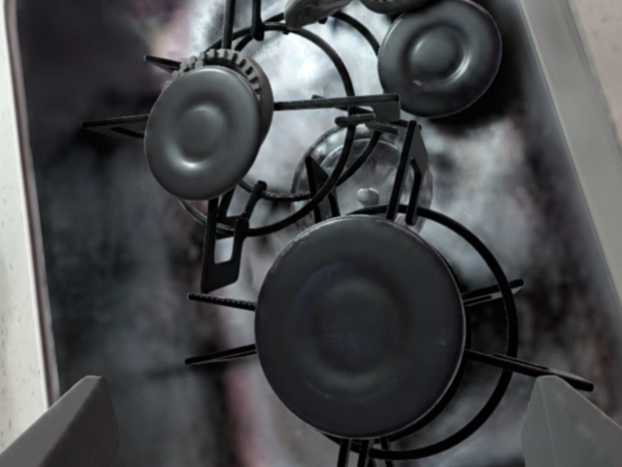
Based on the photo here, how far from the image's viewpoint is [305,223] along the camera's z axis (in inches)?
17.42

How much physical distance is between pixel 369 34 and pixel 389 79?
0.05 metres

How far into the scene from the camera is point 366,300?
0.965ft

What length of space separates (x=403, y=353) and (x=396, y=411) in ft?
0.08

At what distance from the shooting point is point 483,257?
33.5 cm

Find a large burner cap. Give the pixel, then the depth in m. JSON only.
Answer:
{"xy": [340, 340], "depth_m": 0.296}

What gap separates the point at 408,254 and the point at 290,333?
0.07m

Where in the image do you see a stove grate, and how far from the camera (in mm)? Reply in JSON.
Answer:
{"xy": [214, 278], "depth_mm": 367}

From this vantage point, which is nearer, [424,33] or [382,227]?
[382,227]

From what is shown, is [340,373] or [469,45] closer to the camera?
[340,373]

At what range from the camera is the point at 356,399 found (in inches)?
11.33

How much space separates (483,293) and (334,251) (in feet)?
0.29

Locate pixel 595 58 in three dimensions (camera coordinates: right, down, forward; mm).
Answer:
(106, -65, 245)

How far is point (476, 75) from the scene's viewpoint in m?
0.37

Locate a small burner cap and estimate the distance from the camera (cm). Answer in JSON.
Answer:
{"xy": [437, 70], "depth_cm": 38.4}

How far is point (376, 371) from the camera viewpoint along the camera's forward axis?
287 mm

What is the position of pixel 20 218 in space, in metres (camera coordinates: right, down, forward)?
(-0.160, -0.008, 0.359)

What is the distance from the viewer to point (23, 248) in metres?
0.35

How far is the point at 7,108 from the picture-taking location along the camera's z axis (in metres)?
0.38

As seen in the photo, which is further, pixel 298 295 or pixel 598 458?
pixel 298 295
